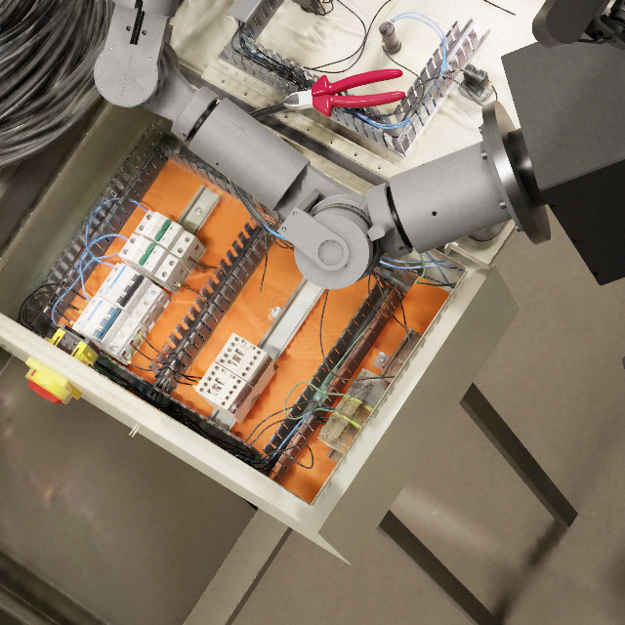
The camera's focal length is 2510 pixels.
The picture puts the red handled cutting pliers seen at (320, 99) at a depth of 316 centimetres.
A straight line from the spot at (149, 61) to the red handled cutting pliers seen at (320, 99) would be 39 centimetres long.
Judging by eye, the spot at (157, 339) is 336 centimetres from the camera.
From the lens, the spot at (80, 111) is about 311 centimetres away.
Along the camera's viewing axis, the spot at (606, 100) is 267 centimetres out.
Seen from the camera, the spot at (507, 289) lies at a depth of 318 centimetres.
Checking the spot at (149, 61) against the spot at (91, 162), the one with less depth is the spot at (149, 61).
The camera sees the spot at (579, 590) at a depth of 392 centimetres.
